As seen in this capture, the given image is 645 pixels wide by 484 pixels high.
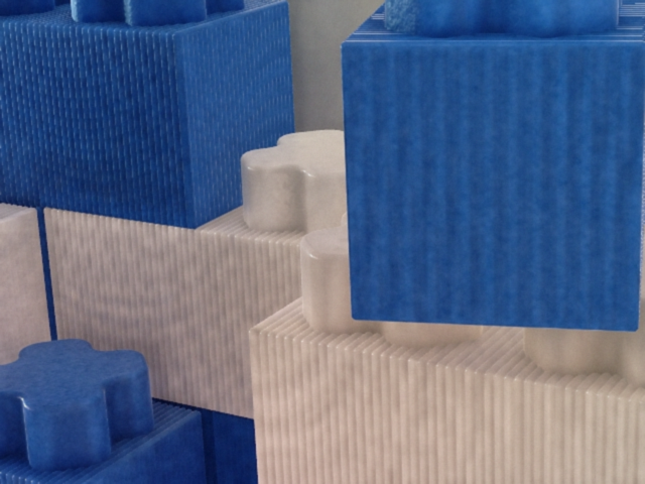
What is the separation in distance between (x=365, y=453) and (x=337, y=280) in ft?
0.35

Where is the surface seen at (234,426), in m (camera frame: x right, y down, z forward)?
(-0.069, 0.145, 1.152)

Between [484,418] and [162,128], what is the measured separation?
37.9cm

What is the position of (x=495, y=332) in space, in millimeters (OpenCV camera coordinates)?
(106, 55, 894)

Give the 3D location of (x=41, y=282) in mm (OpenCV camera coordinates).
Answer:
(-231, 34, 1203)

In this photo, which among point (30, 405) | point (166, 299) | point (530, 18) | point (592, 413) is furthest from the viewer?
point (166, 299)

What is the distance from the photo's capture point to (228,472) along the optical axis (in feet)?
3.83

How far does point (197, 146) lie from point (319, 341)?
0.26 metres

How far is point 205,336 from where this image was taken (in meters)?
1.14

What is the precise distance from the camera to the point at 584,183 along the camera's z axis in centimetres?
73.5

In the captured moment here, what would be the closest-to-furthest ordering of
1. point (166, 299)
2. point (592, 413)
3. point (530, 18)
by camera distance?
1. point (530, 18)
2. point (592, 413)
3. point (166, 299)

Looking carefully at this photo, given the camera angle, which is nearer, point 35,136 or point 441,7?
point 441,7

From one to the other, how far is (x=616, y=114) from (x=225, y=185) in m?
0.47

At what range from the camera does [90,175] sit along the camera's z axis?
1149 mm

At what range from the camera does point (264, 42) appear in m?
1.16

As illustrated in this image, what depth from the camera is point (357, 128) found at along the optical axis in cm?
75.1

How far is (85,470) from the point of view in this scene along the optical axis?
1.07 m

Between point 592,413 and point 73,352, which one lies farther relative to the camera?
point 73,352

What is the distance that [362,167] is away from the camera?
758mm

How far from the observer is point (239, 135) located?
1148 millimetres

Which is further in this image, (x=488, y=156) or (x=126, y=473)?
(x=126, y=473)

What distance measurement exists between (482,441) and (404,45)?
0.25 metres

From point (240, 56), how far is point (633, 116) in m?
0.48
